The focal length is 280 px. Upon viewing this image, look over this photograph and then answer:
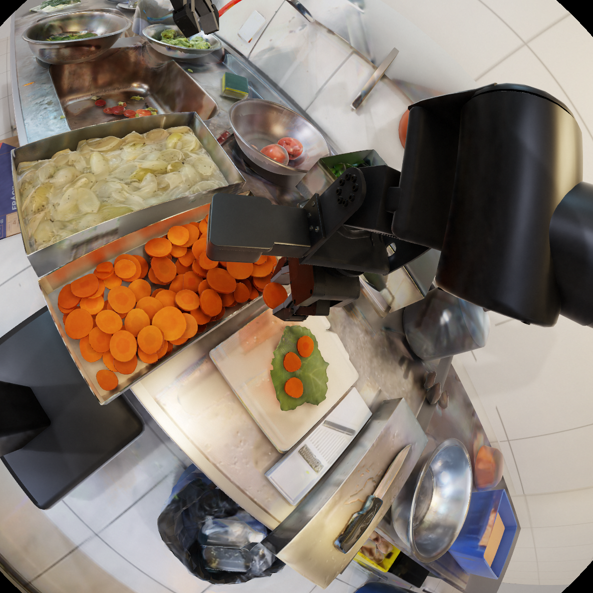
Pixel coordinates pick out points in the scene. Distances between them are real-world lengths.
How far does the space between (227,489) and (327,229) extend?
34.5 centimetres

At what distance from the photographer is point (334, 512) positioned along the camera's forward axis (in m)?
0.312

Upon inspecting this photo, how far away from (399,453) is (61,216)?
651mm

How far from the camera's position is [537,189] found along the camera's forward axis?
7.9 cm

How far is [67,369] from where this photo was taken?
2.166ft

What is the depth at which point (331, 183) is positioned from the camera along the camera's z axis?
43.7 centimetres

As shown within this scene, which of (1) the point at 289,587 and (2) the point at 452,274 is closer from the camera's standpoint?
(2) the point at 452,274

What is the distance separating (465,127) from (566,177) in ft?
0.196

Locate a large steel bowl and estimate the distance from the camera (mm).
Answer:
[439,508], 513 mm

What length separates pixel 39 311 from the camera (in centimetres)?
65.8

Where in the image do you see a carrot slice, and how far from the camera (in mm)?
(121, 301), 303 mm

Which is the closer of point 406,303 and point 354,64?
point 406,303

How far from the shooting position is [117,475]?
0.763m

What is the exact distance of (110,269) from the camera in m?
0.303

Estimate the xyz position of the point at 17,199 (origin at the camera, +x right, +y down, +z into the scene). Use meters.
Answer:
(-0.379, -0.134, 0.218)

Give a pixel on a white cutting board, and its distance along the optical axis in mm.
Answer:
[257,390], 371 mm

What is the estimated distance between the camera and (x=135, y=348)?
0.948 ft

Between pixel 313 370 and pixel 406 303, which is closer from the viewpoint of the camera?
pixel 313 370

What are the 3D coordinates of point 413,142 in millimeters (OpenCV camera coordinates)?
(69, -90, 134)

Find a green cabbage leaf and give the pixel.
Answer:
(311, 373)

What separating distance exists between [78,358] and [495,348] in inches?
37.44
